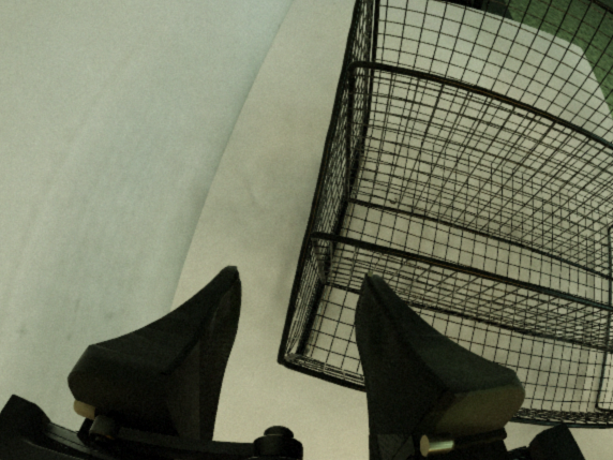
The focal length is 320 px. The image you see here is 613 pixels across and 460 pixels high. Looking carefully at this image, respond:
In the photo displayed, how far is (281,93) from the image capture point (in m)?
0.388

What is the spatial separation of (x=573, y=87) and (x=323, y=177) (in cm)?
54.0

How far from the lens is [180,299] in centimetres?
30.6

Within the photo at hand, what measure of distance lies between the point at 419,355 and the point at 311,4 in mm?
585

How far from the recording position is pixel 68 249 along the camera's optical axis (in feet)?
0.533

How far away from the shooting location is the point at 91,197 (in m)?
0.177

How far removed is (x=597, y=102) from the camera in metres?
0.352

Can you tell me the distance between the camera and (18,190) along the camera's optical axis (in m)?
0.119

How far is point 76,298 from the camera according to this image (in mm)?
174

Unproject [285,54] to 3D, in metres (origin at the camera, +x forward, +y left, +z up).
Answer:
(0.418, 0.029, 0.258)

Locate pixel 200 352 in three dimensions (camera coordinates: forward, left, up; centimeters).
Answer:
(6.9, 2.5, -2.9)

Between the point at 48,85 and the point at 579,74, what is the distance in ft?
2.342

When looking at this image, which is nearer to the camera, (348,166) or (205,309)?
(205,309)

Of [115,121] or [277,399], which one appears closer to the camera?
[115,121]

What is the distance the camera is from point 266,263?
1.022 feet

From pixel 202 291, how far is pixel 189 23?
0.258 m

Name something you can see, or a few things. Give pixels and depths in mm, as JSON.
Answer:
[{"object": "black wire rack", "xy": [350, 190], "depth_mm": 280}]

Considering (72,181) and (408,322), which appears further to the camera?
(72,181)
